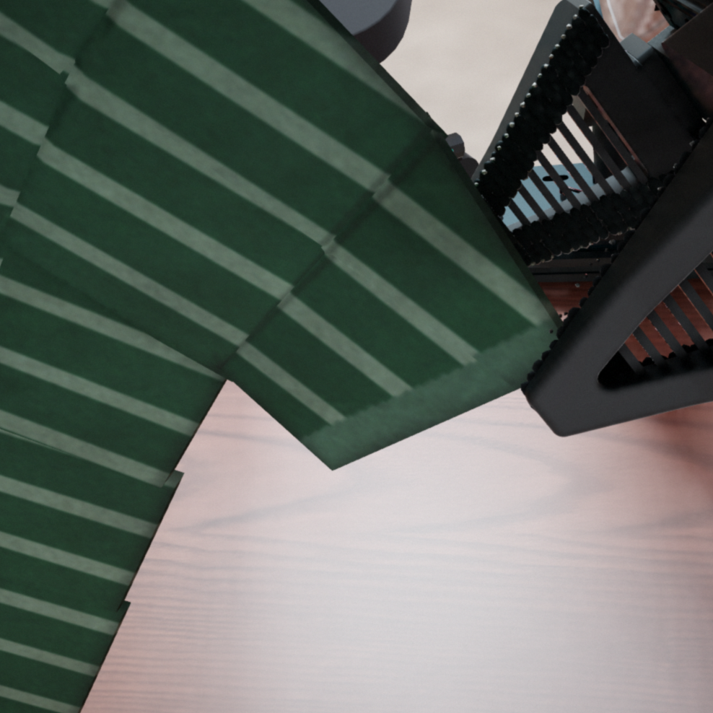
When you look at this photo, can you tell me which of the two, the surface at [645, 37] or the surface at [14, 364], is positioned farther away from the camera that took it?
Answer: The surface at [645, 37], it's more distant.
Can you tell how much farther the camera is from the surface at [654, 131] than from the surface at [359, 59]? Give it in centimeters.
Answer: Roughly 6.0 centimetres farther from the camera.
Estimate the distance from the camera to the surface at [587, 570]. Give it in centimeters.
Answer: Approximately 72.7 centimetres.
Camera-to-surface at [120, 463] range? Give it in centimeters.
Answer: Its depth is about 47.1 centimetres.
